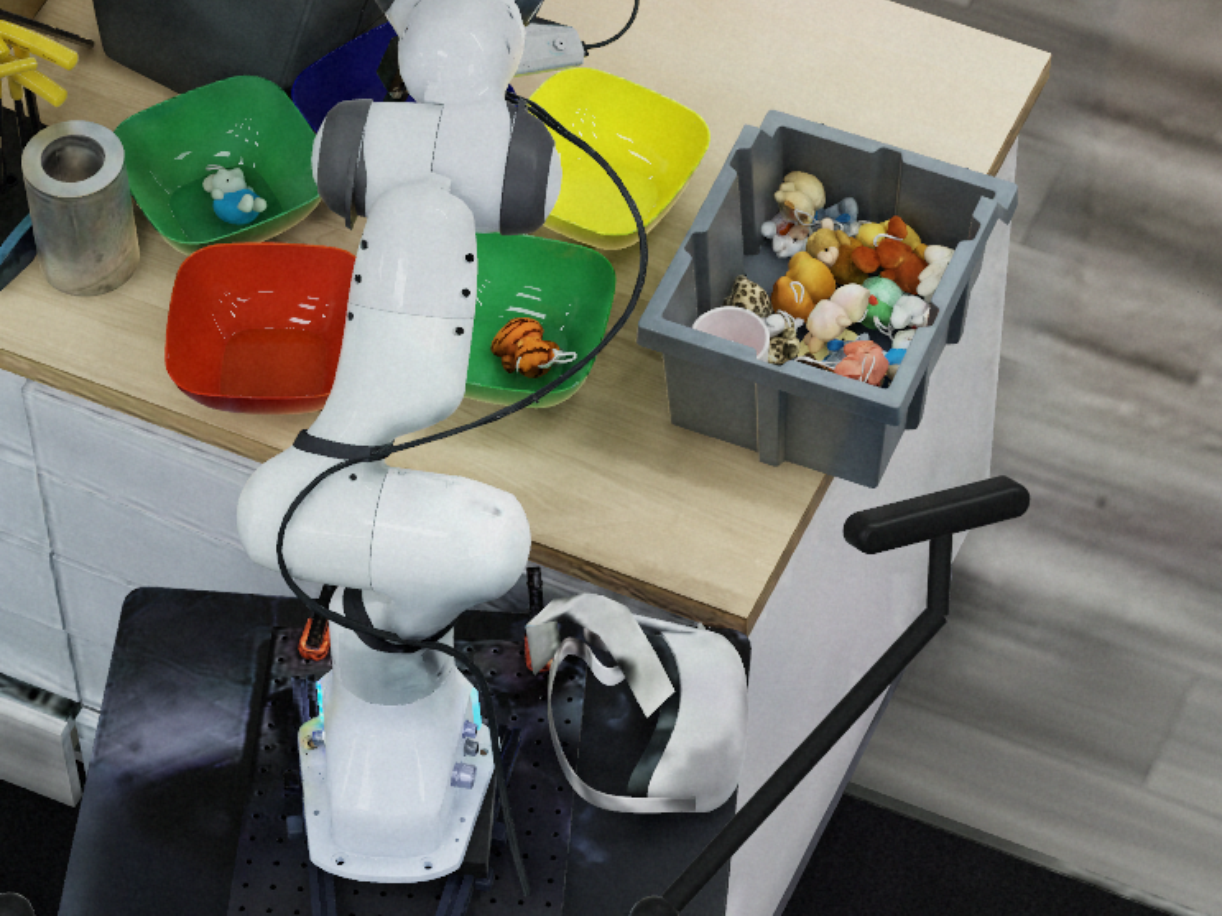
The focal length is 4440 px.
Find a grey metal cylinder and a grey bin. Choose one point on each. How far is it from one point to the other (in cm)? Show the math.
Grey metal cylinder: pixel (73, 175), depth: about 448.6 cm
Grey bin: pixel (731, 392), depth: about 434.1 cm
Gap in the image plane: about 70.3 cm
Depth gap = 448.6 - 434.1 = 14.5 cm
Total distance = sqrt(gap in the image plane^2 + depth gap^2) = sqrt(70.3^2 + 14.5^2) = 71.8 cm
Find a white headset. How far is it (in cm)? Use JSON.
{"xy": [701, 765], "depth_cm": 410.9}
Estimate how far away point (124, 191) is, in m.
4.438
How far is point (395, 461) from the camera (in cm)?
439.1
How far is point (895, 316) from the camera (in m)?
4.461
